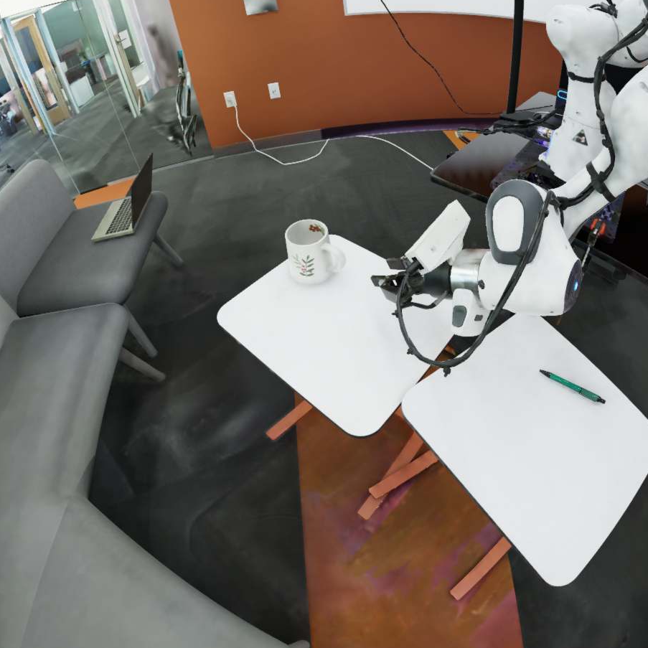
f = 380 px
<question>So which is further, the white side table @ (586, 476) or the laptop @ (117, 222)? Tell me briefly.</question>
<answer>It would be the laptop.</answer>
<question>The white cup @ (307, 251) — depth? Give it in metres. Tell me briefly.</question>
<answer>Approximately 0.736 m.</answer>
<question>closest to cam between point (279, 570) and point (294, 478)? Tell me briefly.</question>
<answer>Point (279, 570) is closer to the camera.</answer>
